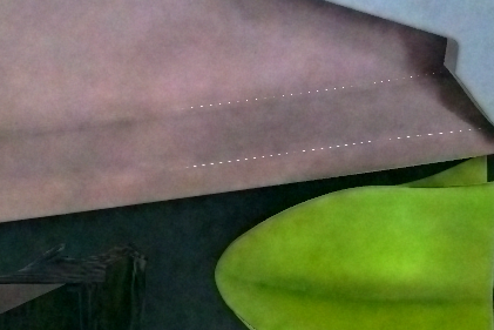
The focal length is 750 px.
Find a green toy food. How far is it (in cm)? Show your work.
Position in the image: (361, 322)
Endpoints: (215, 283), (492, 294)
Size in the image = sqrt((492 - 215)**2 + (294 - 283)**2) = 277 px
Physical size ~ 4.6 cm
Distance = focal length * physical size / size in the image = 750 * 4.6 / 277 = 12.5 cm
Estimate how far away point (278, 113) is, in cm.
12.9
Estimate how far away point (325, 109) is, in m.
0.129
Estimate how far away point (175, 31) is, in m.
0.126
